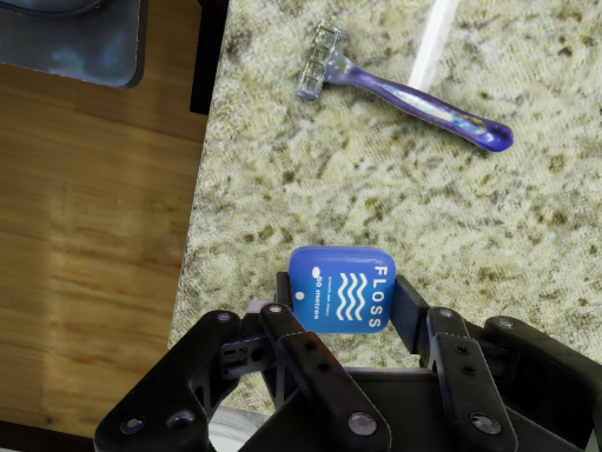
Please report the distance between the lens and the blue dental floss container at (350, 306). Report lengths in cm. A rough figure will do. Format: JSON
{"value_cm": 16}
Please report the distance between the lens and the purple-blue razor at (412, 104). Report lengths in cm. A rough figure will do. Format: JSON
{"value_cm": 18}
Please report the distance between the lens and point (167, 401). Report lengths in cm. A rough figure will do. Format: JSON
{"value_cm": 8}
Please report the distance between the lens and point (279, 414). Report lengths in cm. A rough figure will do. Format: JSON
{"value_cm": 8}
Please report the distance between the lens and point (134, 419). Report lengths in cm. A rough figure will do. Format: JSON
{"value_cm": 7}
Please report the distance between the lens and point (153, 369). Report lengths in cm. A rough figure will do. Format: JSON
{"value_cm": 9}
